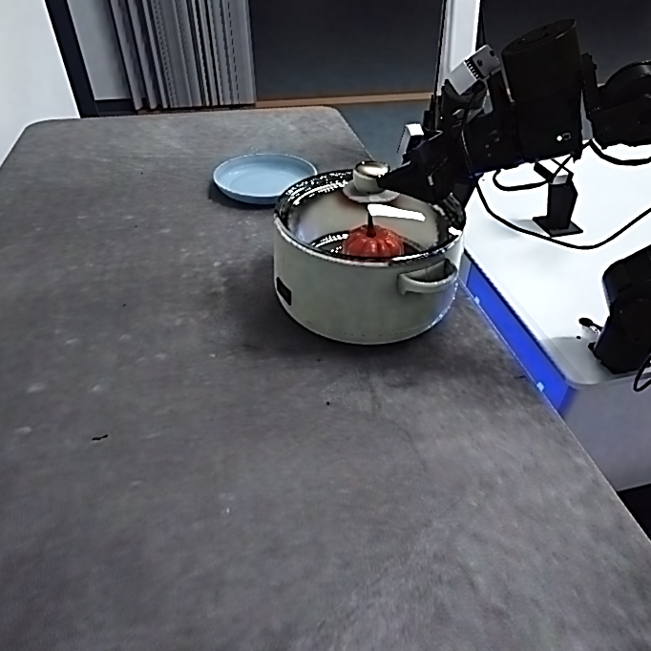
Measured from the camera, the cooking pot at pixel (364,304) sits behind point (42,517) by 11.2cm.
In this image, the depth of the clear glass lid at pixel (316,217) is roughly 58.8cm.
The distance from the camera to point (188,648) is 38.4cm.
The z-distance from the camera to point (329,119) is 130.7cm.
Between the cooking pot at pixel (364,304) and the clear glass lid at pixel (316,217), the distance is 11.6cm.
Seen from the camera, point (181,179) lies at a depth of 102.4cm.
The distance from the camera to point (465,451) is 52.1cm.
